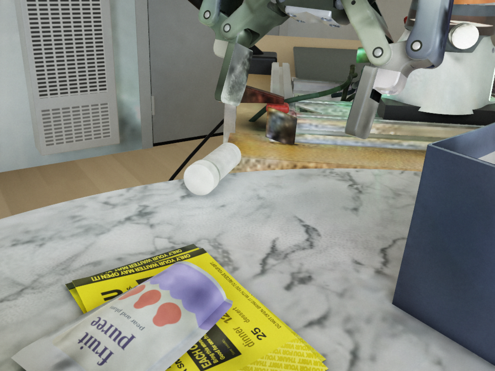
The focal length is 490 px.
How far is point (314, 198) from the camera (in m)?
0.492
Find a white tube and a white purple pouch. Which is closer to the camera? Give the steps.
White tube: pixel (228, 150), depth: about 53.0 cm
White purple pouch: pixel (162, 316), depth: about 28.5 cm
Depths: 28.5 < 53.0
Answer: white purple pouch
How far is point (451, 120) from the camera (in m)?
0.713
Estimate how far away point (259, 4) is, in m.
0.292
